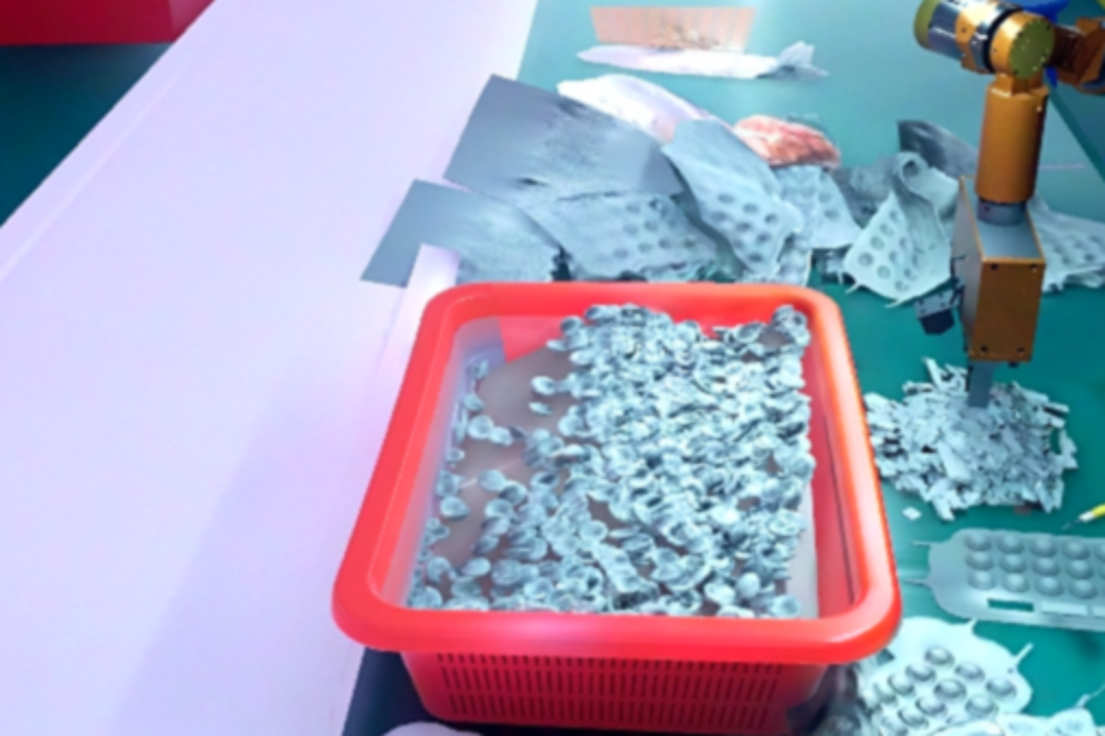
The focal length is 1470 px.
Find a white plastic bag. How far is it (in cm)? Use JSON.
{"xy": [744, 68], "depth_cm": 205.6}
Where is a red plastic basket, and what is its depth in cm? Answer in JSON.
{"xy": [633, 673], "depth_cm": 89.2}
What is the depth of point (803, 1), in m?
2.372
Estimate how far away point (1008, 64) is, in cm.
103.1
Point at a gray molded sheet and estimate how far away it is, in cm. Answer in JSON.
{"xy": [888, 234], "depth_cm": 150.4}
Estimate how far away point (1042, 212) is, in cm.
159.9
